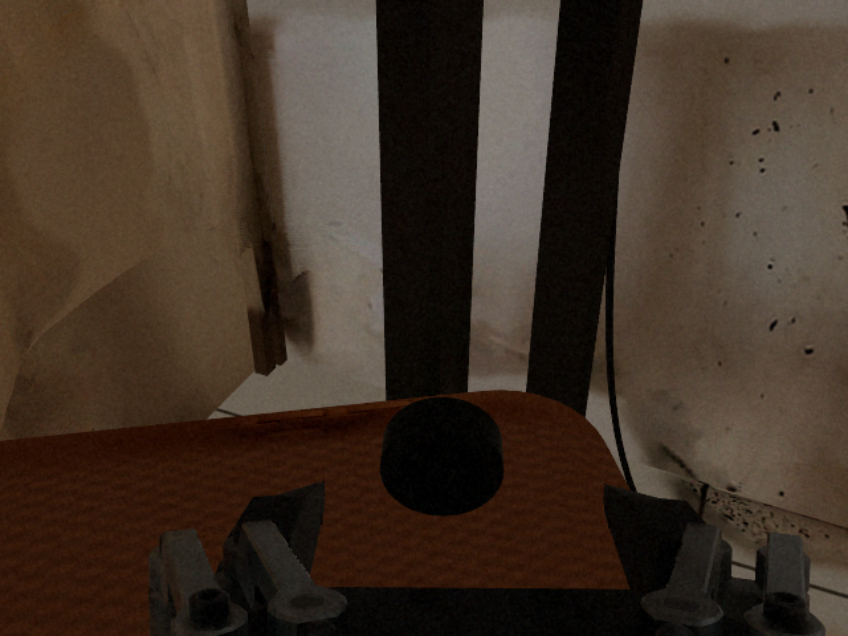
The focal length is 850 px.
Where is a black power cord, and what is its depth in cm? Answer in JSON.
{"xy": [618, 433], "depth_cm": 81.5}
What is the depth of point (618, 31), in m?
0.408
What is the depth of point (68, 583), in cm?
26.7
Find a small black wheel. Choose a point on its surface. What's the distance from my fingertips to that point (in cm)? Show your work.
Where the fingertips would meet: at (462, 488), depth ≈ 23.0 cm
Small black wheel: at (452, 463), depth ≈ 27.8 cm
Forward = object depth − fingertip depth = 27.8 − 23.0 = 4.8 cm
Right of the fingertips ≈ -0.1 cm
Down from the fingertips ≈ 0.1 cm
Distance = √(forward² + right² + down²) = √(4.8² + (-0.1)² + 0.1²) = 4.8 cm
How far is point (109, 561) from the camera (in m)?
0.274
